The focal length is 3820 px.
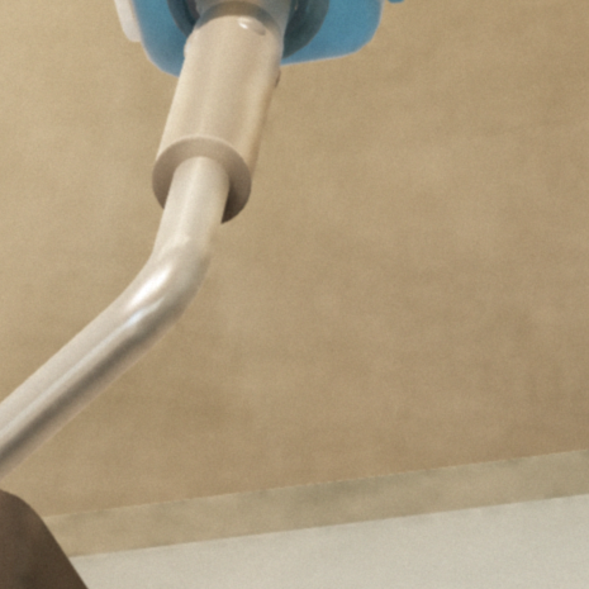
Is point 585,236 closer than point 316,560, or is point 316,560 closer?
point 316,560

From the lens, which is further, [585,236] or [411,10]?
[411,10]

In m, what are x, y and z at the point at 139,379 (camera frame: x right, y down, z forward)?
(-0.064, 0.035, 1.591)

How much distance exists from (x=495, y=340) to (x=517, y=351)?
0.015m

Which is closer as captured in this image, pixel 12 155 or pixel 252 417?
pixel 252 417

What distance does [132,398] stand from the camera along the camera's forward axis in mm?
1578

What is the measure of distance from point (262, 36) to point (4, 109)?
108.4cm

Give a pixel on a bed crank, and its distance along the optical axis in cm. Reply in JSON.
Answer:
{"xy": [233, 82], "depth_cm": 76.9}

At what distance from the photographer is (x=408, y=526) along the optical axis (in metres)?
1.054

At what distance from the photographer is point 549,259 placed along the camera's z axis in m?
1.614

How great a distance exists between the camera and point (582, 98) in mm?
1749

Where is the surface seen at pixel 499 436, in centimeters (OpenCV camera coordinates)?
(8.0, 5.5, 149.0)

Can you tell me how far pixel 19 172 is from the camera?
70.86 inches

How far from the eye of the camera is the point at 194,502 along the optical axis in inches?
42.61

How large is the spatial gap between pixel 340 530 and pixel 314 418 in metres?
0.475

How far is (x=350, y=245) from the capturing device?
1.663 m

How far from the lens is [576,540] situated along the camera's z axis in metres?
1.051

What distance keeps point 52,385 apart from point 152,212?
1021 millimetres
